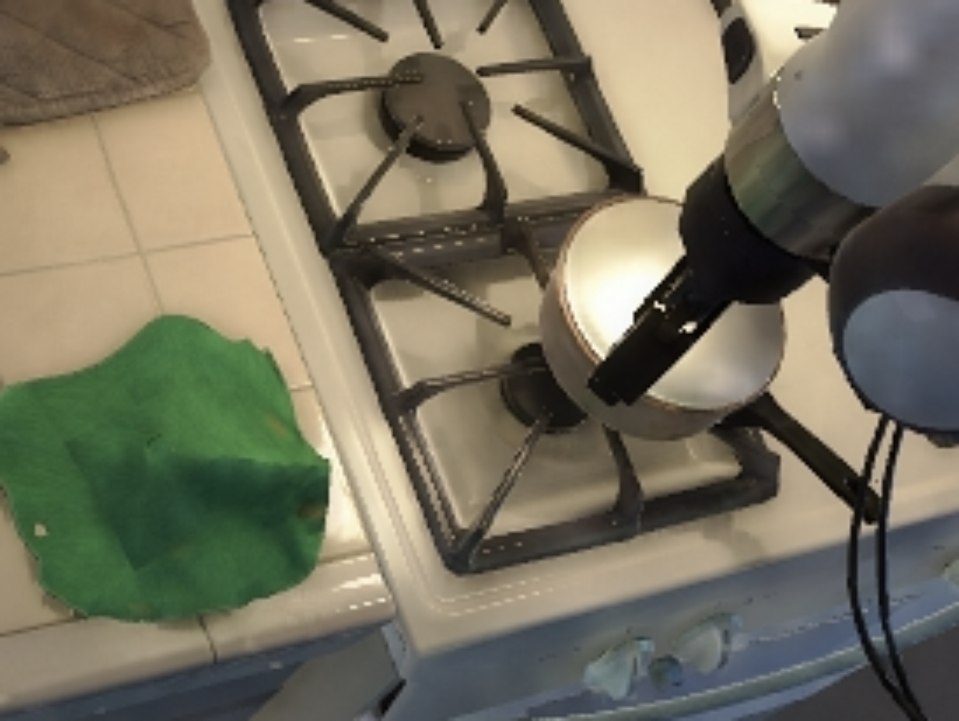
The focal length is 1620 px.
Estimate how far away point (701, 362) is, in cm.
101.0
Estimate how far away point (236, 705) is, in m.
1.173
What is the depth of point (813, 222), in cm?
72.3
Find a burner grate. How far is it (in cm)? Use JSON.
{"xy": [449, 253], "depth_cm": 109.9}
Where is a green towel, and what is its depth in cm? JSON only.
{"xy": [159, 509], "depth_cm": 93.4}
